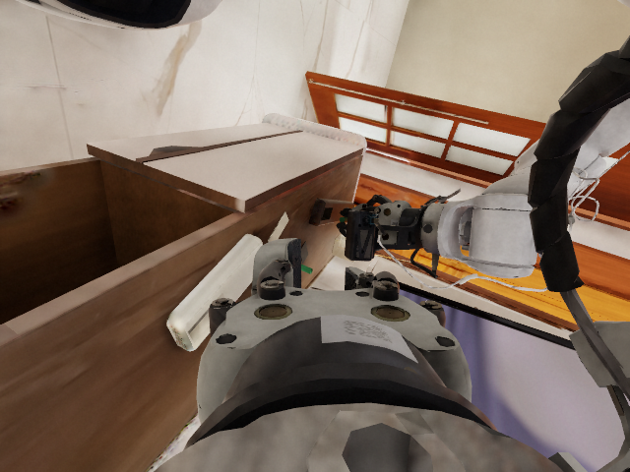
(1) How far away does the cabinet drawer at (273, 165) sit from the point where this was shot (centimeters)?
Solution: around 47.5 cm
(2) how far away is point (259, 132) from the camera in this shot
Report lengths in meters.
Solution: around 0.685 m
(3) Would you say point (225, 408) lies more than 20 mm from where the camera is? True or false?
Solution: true
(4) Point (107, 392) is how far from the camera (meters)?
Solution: around 0.249 m
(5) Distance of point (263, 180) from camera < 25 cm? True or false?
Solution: false
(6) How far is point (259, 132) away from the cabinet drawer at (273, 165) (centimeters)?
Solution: around 25.1 cm
